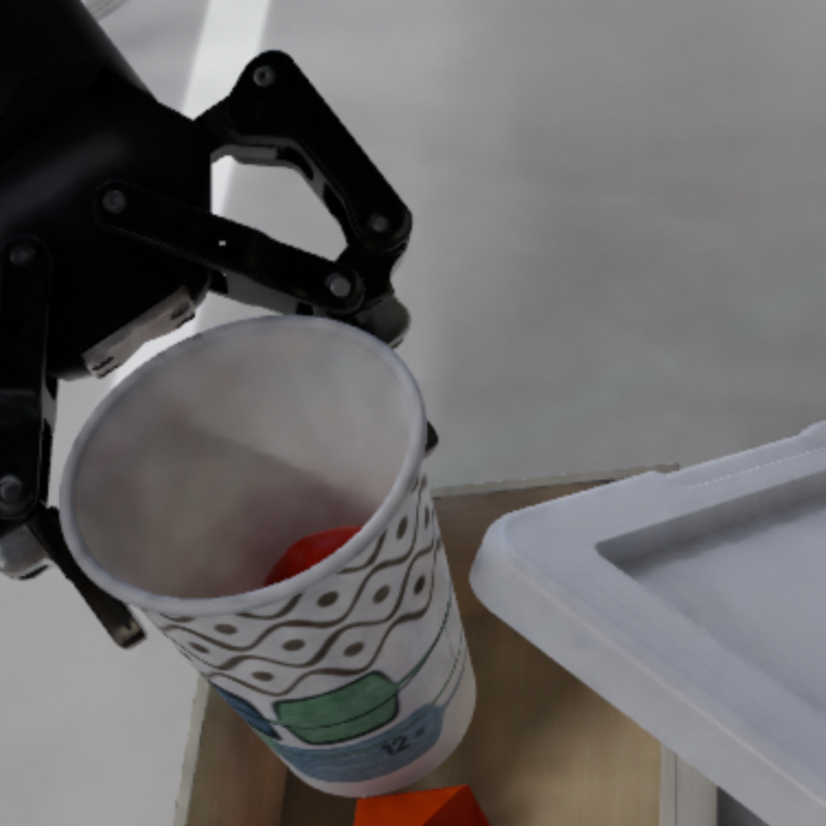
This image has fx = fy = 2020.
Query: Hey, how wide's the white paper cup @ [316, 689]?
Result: 83mm
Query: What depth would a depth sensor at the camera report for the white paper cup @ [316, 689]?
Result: 491mm
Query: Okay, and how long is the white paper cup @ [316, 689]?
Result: 124mm
